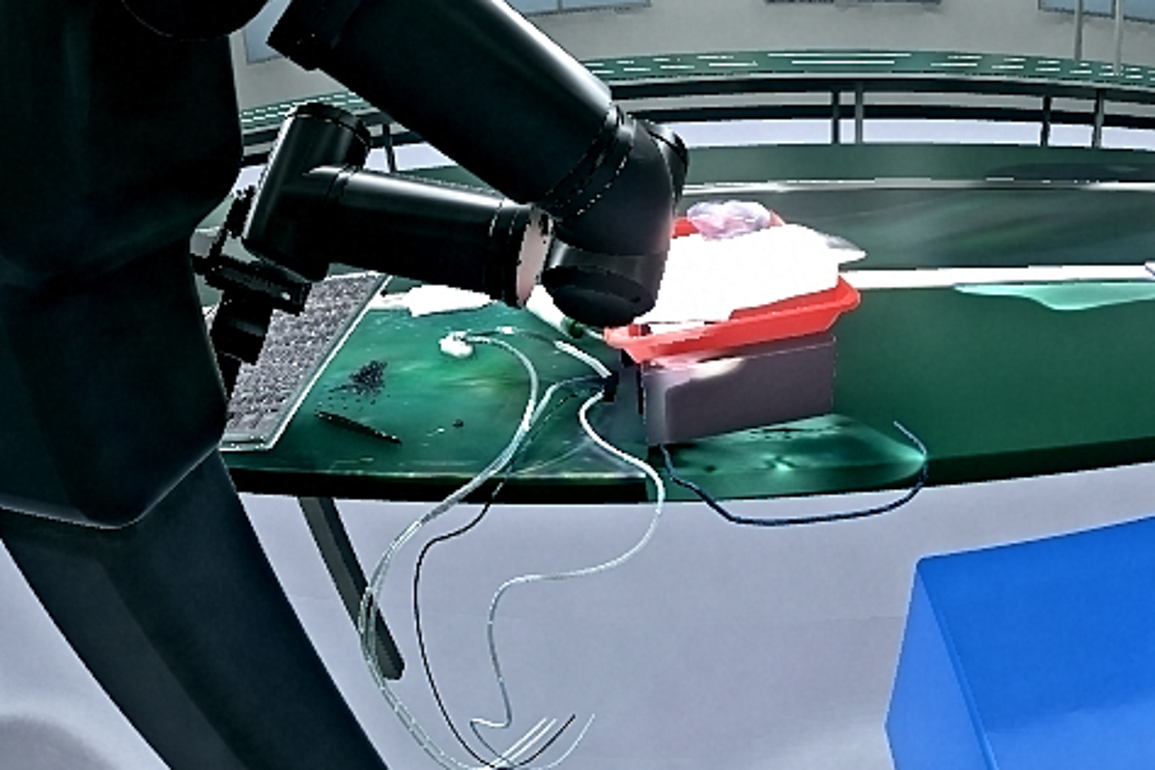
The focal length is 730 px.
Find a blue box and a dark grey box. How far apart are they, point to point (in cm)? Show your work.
Blue box: pixel (1036, 727), depth ≈ 61.5 cm
Dark grey box: pixel (673, 410), depth ≈ 60.7 cm
Difference in the image plane ≈ 50.9 cm
Depth difference = 61.5 - 60.7 = 0.8 cm
Straight-line distance = √(difference in the image plane² + depth difference²) = √(50.9² + 0.8²) = 50.9 cm
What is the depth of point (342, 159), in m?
0.50
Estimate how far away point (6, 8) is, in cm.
19.5
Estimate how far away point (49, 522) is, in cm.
34.0
